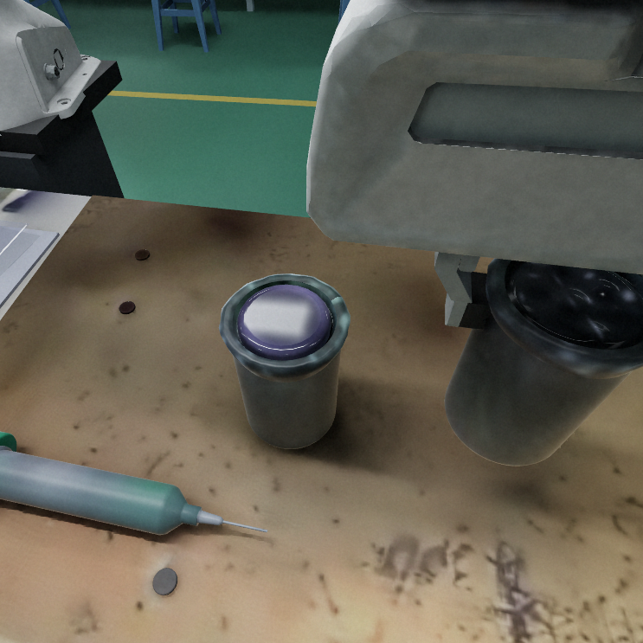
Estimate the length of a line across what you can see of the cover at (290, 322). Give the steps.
Physical size ≈ 4.6 cm
Opposite edges: (237, 322), (330, 322)
Apparent size = 330 − 237 = 93 px
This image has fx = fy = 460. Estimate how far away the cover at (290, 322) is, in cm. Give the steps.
Distance from the camera = focal length × physical size ÷ apparent size = 460 × 4.6 ÷ 93 = 22.8 cm
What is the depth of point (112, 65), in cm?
63.0
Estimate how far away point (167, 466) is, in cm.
28.6
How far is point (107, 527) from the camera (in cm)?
26.4
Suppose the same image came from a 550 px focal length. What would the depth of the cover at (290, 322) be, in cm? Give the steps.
Distance from the camera = focal length × physical size ÷ apparent size = 550 × 4.6 ÷ 93 = 27.2 cm
